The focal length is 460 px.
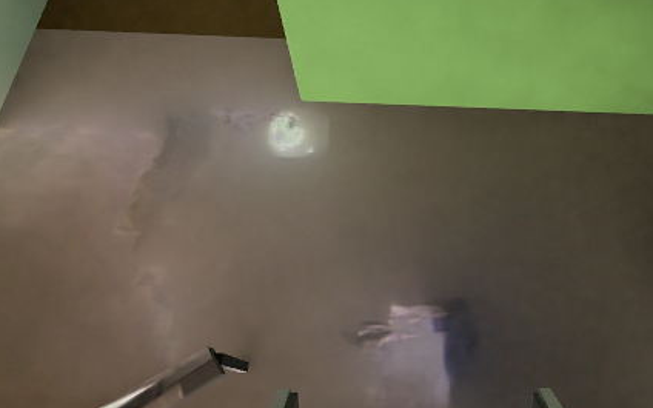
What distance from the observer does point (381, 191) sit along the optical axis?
1379 millimetres

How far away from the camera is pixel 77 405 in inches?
48.16

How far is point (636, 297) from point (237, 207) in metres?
1.16

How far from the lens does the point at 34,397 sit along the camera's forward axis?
124.3 cm

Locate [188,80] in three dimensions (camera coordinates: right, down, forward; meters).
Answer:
(-0.442, -0.405, 1.612)

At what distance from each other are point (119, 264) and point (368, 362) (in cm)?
74.2

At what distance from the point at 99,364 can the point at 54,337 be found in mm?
145

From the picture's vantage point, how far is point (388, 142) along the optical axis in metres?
1.45

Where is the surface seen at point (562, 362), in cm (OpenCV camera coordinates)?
(61.9, 41.5, 112.8)

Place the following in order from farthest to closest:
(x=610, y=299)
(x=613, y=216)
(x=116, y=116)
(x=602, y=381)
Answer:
(x=116, y=116) → (x=613, y=216) → (x=610, y=299) → (x=602, y=381)

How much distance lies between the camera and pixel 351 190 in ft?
4.56

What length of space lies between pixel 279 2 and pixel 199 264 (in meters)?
0.72

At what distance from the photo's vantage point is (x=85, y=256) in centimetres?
138.7

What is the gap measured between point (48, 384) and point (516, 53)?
149.2cm

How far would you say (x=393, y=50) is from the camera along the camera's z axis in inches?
50.20

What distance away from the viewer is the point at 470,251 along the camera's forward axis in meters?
1.27

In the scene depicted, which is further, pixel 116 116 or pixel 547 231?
pixel 116 116

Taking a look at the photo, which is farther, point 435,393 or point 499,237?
point 499,237

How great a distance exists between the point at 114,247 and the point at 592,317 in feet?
4.39

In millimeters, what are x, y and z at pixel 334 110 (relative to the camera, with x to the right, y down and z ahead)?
(35, -303, 1514)

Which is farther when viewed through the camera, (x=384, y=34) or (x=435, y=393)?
(x=384, y=34)

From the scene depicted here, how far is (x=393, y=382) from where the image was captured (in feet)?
3.80

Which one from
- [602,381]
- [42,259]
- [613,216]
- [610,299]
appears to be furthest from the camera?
[42,259]
